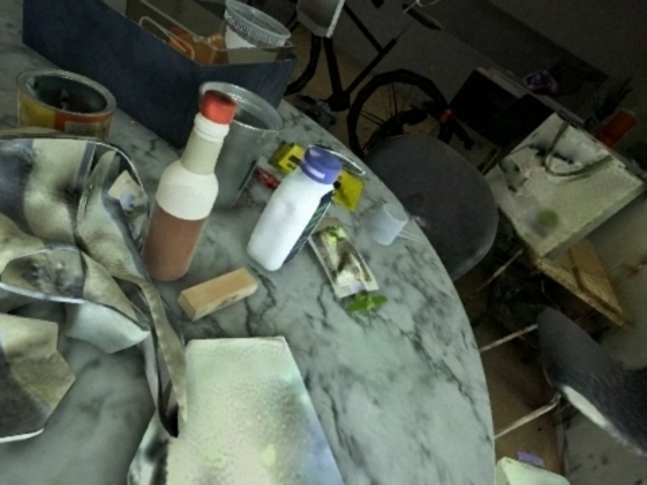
Which one is more distant from the lens: the brown sauce bottle near column 179, row 185 or the spot at column 3, row 240? Tell me briefly.
I think the brown sauce bottle near column 179, row 185.
Say how far the food pouch near column 343, row 264 is from the spot at column 321, row 14. Use centimeters. Tell me briefly.
It comes to 39.0 cm.
I want the one farther from the camera, the food pouch near column 343, row 264 or the spot at column 89, row 407. Tell me briefly.
The food pouch near column 343, row 264 is the farther one.
Could you estimate how far the spot at column 321, row 14 is from the camera in centimeters? Tell me briefly.
57.6 cm.
